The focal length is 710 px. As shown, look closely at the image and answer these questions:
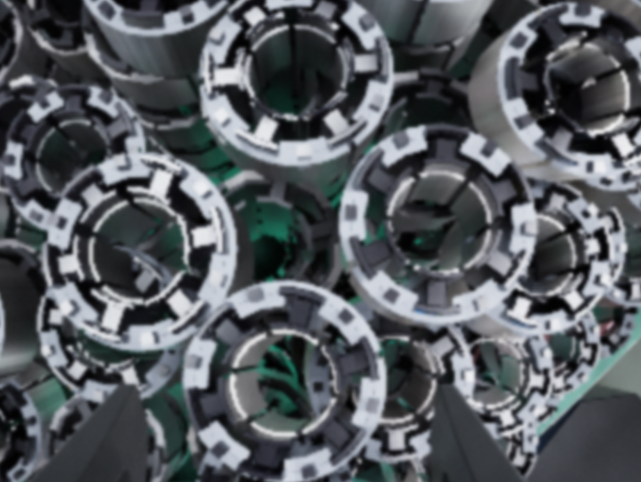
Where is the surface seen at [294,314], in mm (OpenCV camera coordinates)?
(-5, 13, 127)

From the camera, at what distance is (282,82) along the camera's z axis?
19.3 centimetres

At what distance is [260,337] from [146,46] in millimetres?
65

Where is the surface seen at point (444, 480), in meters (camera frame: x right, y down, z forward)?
(0.021, 0.040, 0.111)

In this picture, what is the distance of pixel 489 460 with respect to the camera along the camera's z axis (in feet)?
0.307

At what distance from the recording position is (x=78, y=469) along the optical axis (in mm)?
91

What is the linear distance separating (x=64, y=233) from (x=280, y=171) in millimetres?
44

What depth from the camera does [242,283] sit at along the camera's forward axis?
0.459ft

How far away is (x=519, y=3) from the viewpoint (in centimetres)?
17.5

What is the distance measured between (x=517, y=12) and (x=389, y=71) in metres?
0.067

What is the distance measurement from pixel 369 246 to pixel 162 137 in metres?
0.107

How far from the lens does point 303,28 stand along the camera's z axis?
0.134 metres

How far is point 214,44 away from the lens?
0.439 ft

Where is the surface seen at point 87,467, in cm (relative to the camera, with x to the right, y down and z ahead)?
(-3.3, 3.1, 9.2)

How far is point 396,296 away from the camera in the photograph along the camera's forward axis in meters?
0.125

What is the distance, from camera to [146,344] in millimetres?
123
